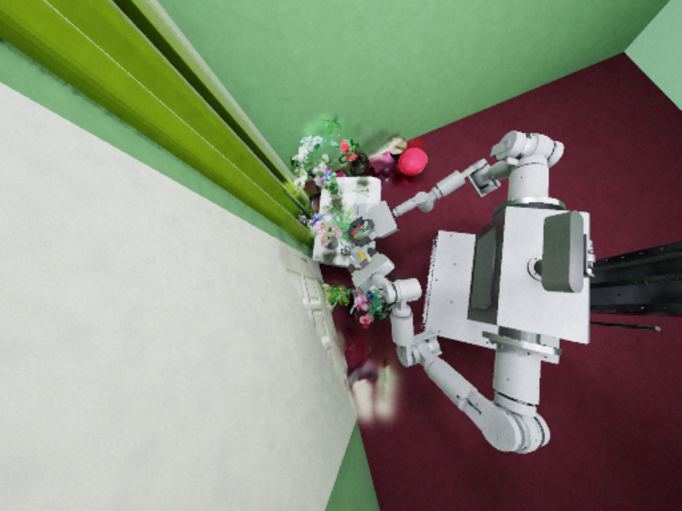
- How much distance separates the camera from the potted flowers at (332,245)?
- 132.1 cm
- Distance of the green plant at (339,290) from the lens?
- 135.5 cm
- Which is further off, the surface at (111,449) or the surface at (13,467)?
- the surface at (111,449)
